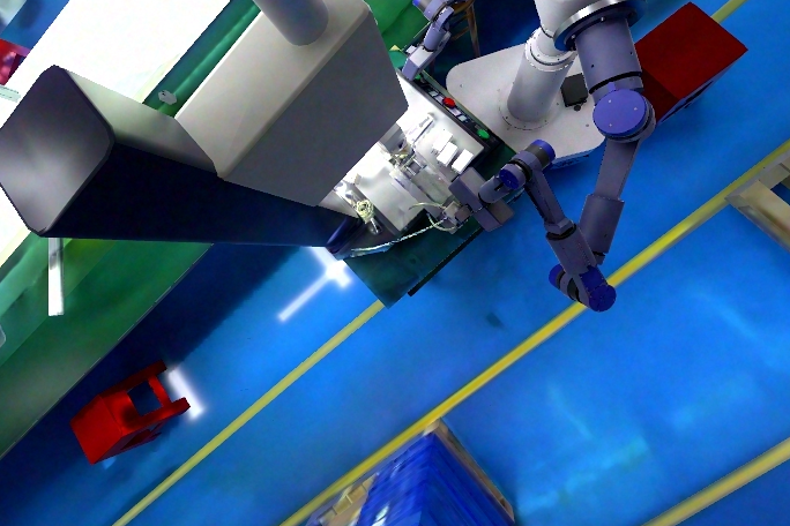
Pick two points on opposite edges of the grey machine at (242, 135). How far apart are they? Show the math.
Actual span ≈ 43.2 cm
Edges: (134, 241), (371, 10)
Span in pixels = √((371 − 134)² + (241 − 10)²) = 331 px
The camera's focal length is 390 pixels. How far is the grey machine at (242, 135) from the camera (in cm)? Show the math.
Depth = focal length × actual span / span in pixels = 390 × 43.2 / 331 = 50.9 cm
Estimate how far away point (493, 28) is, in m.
2.142
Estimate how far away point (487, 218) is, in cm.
91.8
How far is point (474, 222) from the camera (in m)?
1.280
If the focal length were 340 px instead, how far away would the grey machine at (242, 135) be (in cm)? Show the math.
Depth = focal length × actual span / span in pixels = 340 × 43.2 / 331 = 44.4 cm
